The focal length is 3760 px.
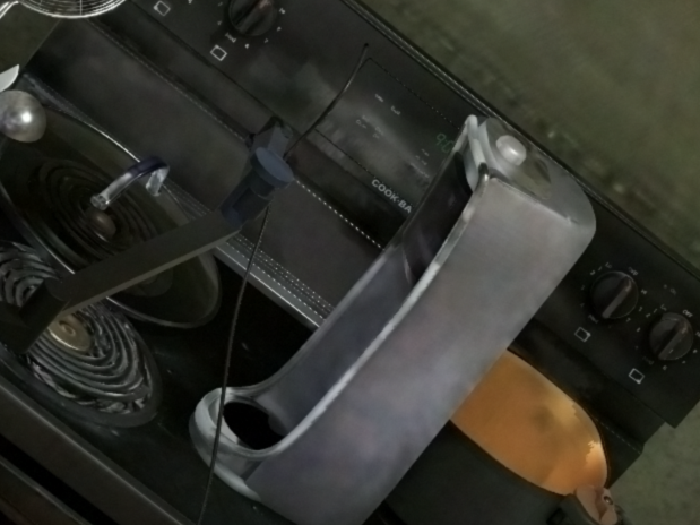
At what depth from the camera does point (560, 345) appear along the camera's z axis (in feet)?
12.947

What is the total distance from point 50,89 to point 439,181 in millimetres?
568

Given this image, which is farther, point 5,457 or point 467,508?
point 467,508

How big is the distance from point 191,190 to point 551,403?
43.7cm

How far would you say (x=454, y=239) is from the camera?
11.240 ft

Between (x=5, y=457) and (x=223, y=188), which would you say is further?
(x=223, y=188)

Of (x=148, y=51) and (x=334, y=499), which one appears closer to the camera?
(x=334, y=499)

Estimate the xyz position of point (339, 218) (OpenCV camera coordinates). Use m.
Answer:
(-0.011, -0.045, 3.907)

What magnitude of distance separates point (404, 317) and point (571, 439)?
0.420 metres

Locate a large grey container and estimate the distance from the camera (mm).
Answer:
(525, 230), 3430 mm

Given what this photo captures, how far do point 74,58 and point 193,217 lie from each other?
8.09 inches

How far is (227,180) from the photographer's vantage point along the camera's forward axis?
12.823 feet

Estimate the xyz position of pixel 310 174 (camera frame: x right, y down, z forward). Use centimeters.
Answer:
(-4.1, -9.1, 391.6)

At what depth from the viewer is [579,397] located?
3.956 metres

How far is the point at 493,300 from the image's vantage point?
3.468m

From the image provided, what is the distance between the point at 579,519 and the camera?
3.631 meters

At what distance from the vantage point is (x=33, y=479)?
342.9 centimetres

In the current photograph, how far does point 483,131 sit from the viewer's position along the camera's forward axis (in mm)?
3452
